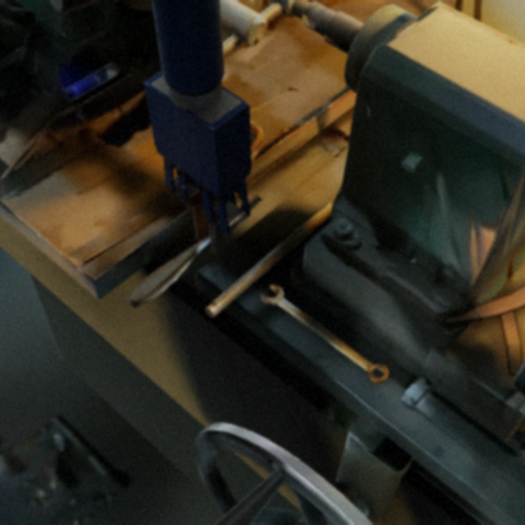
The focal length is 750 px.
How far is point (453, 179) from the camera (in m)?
0.637
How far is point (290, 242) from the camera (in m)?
0.805
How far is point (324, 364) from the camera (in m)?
0.730
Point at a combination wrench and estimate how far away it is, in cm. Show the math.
Position in the image: (352, 354)
Edges: (274, 296), (385, 380)
Apparent span = √((385 − 274)² + (380 − 296)²) = 139 px
Real span ≈ 14.3 cm
Distance from the camera = focal length × real span ÷ apparent span = 750 × 14.3 ÷ 139 = 77.2 cm
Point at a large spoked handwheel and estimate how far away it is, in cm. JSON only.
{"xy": [337, 503], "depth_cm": 62.2}
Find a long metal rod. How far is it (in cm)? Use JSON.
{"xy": [249, 278], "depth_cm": 77.2}
